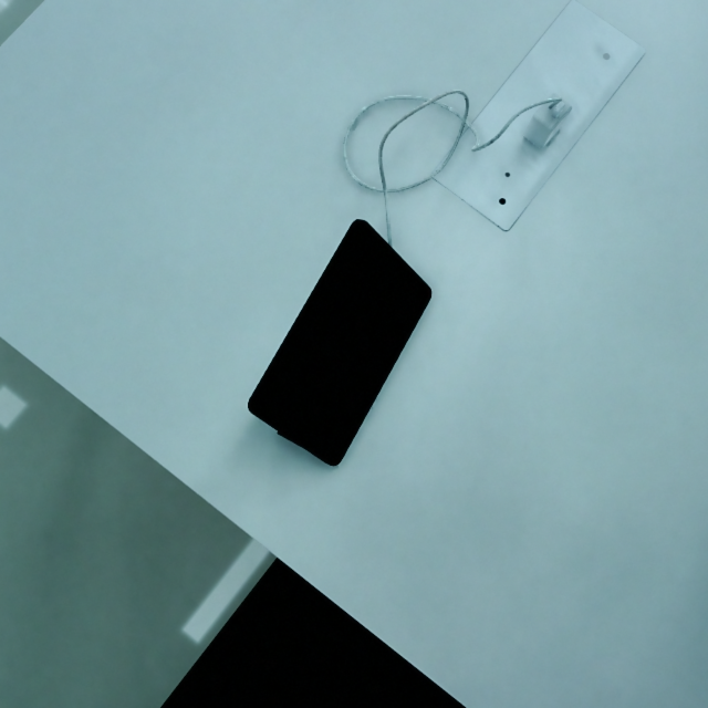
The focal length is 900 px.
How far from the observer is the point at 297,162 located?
1.05m

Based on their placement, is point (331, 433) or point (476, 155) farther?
point (476, 155)

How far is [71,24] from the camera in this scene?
107.7 centimetres

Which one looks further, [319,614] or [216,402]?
[319,614]

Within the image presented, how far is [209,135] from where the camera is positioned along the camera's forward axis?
3.466ft

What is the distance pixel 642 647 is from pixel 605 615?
1.97 inches

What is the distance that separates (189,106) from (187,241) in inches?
6.58

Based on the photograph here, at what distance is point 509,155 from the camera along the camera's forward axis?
1.07m

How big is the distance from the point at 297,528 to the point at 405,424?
16.4 cm

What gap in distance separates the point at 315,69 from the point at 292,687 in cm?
110.9

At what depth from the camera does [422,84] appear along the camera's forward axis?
108.1 cm

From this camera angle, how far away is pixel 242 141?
1.06 m

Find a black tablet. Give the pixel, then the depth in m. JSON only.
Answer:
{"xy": [377, 312], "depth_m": 0.967}

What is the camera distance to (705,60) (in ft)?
3.62

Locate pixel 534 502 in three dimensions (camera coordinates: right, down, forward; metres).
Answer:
(0.198, 0.163, 0.986)

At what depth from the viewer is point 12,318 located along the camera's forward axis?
100.3 centimetres

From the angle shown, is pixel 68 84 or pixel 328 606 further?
pixel 328 606

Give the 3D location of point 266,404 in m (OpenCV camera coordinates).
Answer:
(-0.087, 0.050, 0.888)

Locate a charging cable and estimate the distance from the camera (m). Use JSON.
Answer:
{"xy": [556, 100], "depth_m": 0.974}
